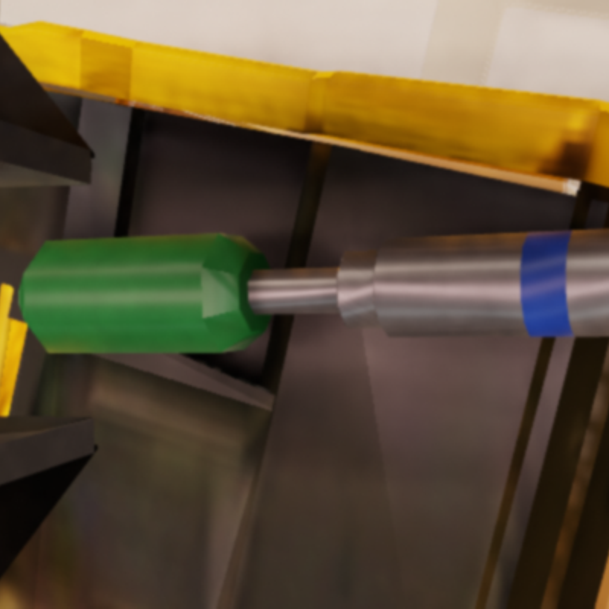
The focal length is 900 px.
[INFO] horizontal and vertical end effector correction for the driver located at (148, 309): right 1.5cm, then down 0.2cm
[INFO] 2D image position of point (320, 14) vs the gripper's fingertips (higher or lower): higher
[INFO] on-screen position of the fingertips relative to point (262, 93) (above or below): below
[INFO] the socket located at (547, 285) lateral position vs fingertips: right 9.2cm
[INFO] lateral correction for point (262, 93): right 2.8cm
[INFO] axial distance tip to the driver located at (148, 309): 1.8cm
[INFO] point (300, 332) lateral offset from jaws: right 3.9cm
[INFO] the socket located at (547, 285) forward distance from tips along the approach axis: 0.8cm
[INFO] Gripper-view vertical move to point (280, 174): up
